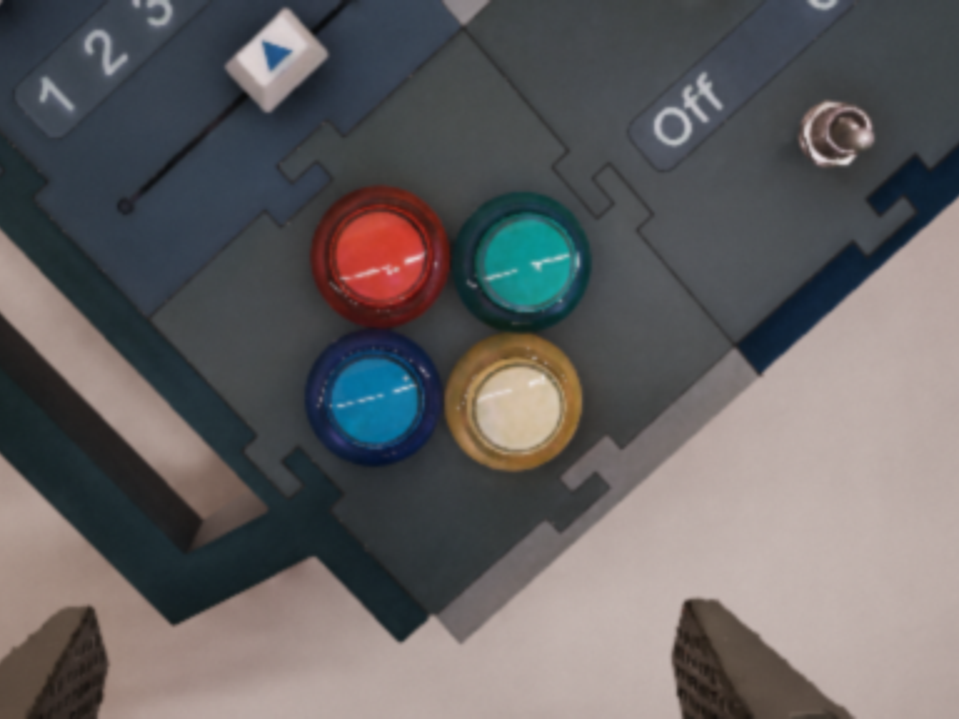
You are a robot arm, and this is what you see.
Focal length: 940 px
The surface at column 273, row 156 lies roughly 13 cm from the fingertips.
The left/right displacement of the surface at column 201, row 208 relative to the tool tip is 5 cm left.
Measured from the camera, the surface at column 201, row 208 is 22 cm away.
